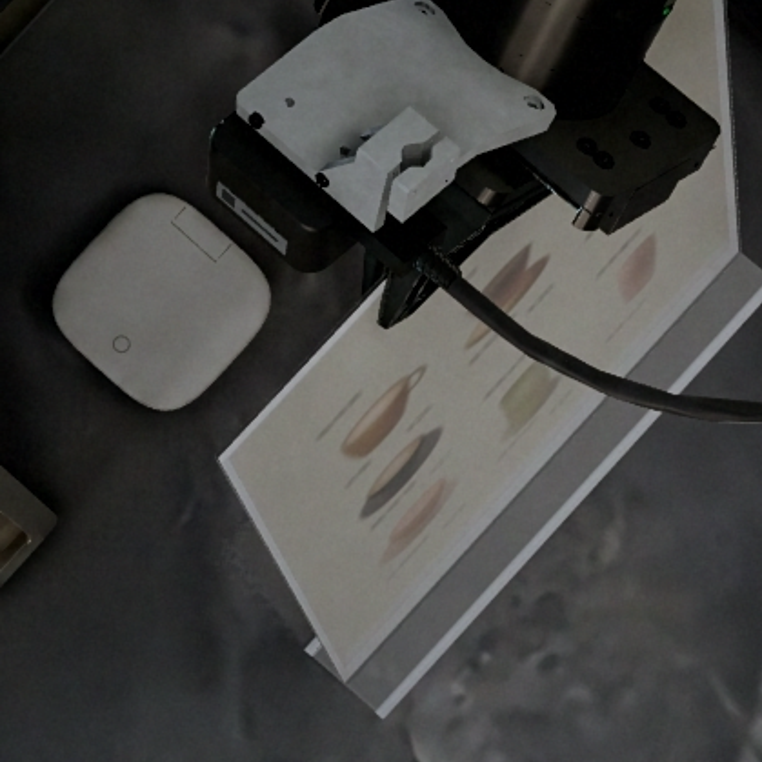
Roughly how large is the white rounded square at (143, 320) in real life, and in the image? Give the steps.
Real size ≈ 6.8 cm
Edge pixels: (100, 369), (223, 233)
Apparent size = √((223 - 100)² + (369 - 233)²) = 183 px
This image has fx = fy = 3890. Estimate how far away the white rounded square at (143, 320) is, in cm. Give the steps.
Distance from the camera = focal length × real size / apparent size = 3890 × 6.8 / 183 = 144.5 cm
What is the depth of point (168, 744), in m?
1.44
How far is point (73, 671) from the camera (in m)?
1.44
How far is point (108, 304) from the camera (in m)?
1.44
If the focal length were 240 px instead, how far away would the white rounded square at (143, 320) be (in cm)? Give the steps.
Distance from the camera = focal length × real size / apparent size = 240 × 6.8 / 183 = 8.9 cm
